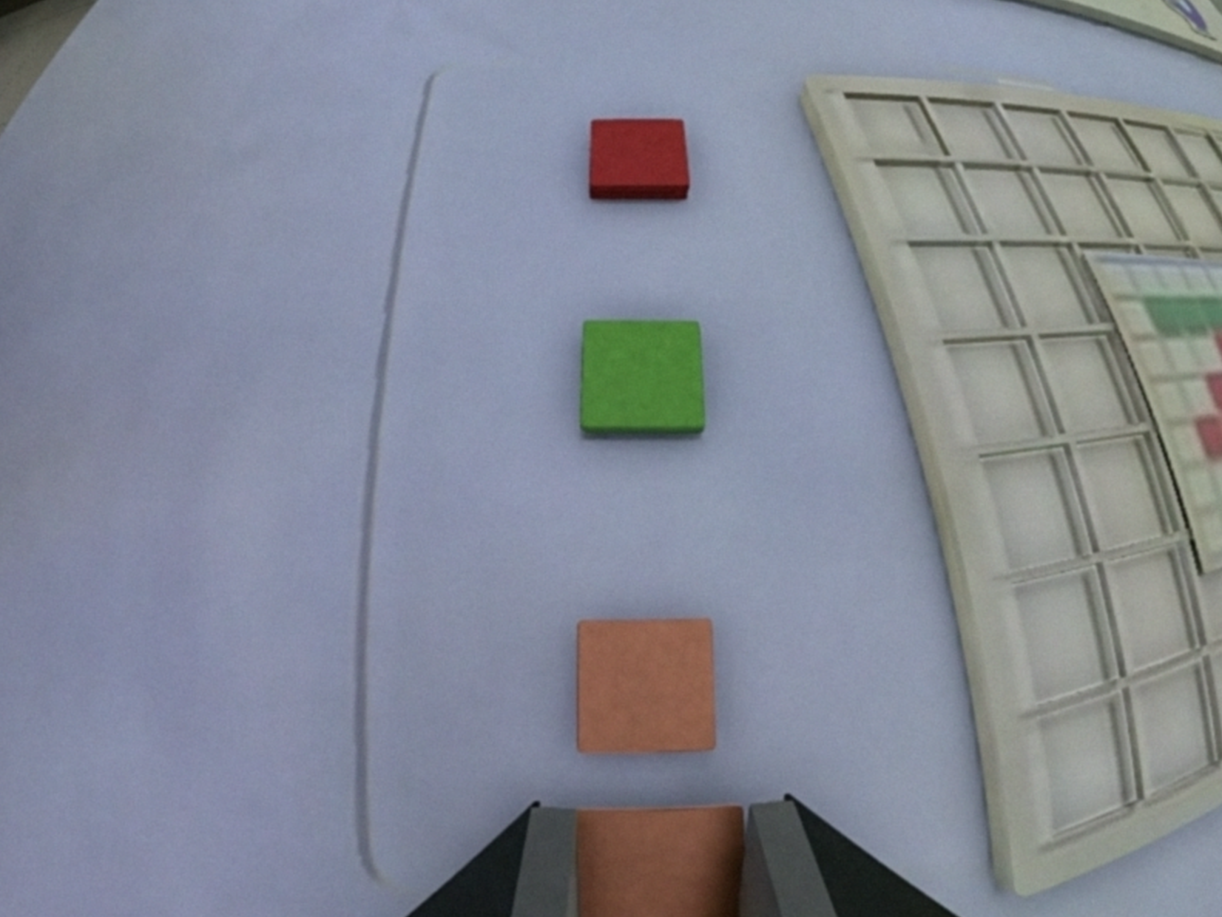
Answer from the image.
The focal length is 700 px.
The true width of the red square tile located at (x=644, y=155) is 2.5 cm.
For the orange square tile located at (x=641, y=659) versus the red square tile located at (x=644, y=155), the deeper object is the red square tile.
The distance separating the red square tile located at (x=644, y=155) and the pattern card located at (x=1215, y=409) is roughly 17.1 cm.
